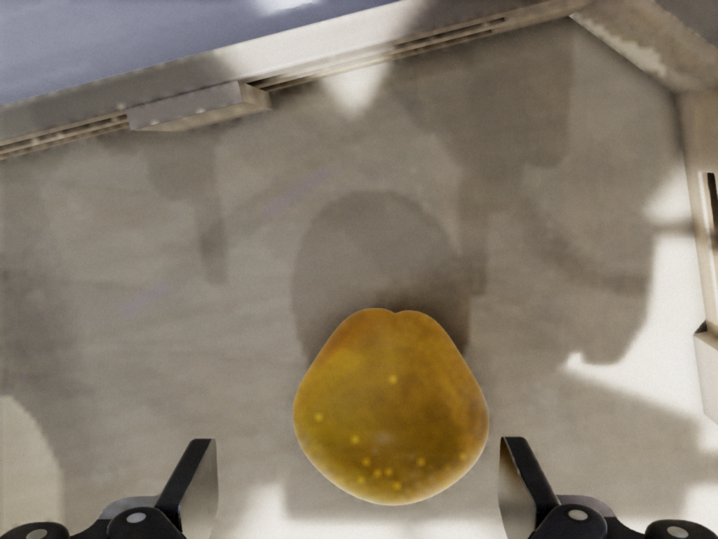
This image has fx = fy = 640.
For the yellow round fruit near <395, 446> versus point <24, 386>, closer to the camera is the yellow round fruit near <395, 446>.
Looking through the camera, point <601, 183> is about 0.21 m away.
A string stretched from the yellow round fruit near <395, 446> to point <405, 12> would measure 0.11 m.
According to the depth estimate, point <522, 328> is 0.22 m from the camera.
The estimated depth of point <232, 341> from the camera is 0.23 m.
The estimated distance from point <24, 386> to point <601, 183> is 0.22 m.
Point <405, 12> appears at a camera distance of 0.16 m.
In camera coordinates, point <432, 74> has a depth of 0.21 m.
